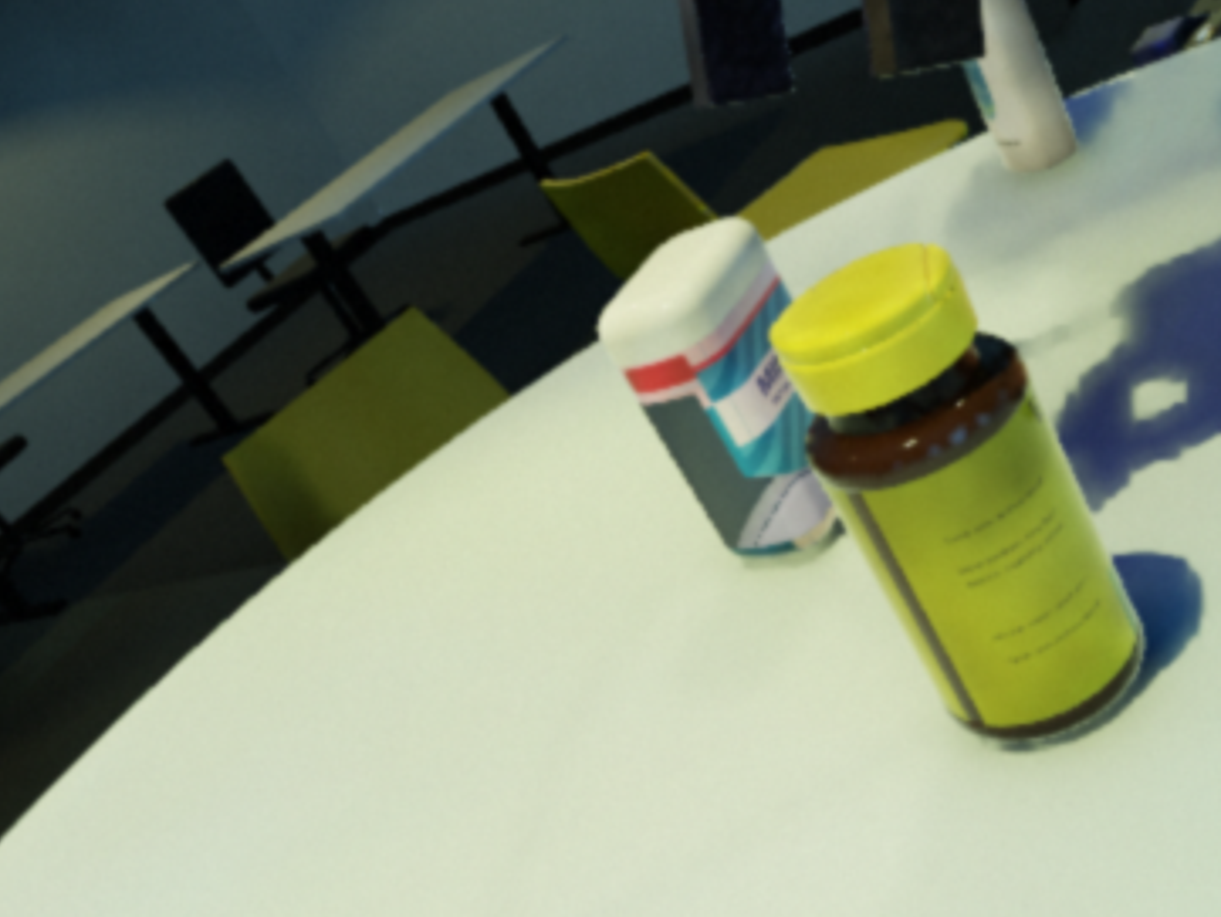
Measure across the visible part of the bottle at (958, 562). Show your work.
True size ≈ 4.7 cm
Edges: (886, 600), (1084, 499)
Apparent size = √((1084 - 886)² + (600 - 499)²) = 222 px
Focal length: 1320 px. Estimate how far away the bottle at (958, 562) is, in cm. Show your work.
Distance from the camera = focal length × true size / apparent size = 1320 × 4.7 / 222 = 27.9 cm
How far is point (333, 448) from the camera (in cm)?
154.3
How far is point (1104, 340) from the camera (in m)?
0.432
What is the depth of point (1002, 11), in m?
0.540
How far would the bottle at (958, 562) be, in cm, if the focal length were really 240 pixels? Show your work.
Distance from the camera = focal length × true size / apparent size = 240 × 4.7 / 222 = 5.1 cm
